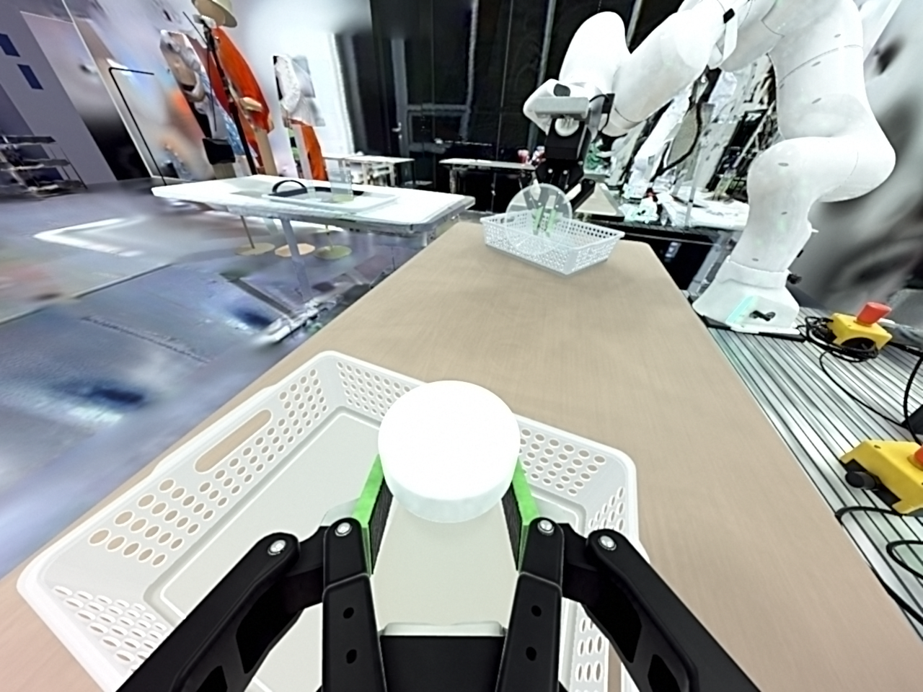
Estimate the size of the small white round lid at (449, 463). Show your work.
Actual size ~ 5.5 cm
Endpoints: (449, 381), (449, 522)
Size in the image = 522 - 381 = 141 px
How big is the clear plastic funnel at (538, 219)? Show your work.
Actual size ~ 10.0 cm
Endpoints: (504, 219), (571, 219)
Size in the image = 571 - 504 = 67 px
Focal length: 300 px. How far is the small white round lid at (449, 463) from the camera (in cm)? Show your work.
Distance = focal length * actual size / size in the image = 300 * 5.5 / 141 = 11.7 cm
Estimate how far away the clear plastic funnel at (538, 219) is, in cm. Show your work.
Distance = focal length * actual size / size in the image = 300 * 10.0 / 67 = 44.8 cm
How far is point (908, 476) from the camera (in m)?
0.374
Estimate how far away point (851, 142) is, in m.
0.552
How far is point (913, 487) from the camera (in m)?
0.369
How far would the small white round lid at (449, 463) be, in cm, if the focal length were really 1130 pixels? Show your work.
Distance = focal length * actual size / size in the image = 1130 * 5.5 / 141 = 44.1 cm
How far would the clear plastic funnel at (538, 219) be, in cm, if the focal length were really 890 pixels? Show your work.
Distance = focal length * actual size / size in the image = 890 * 10.0 / 67 = 132.8 cm
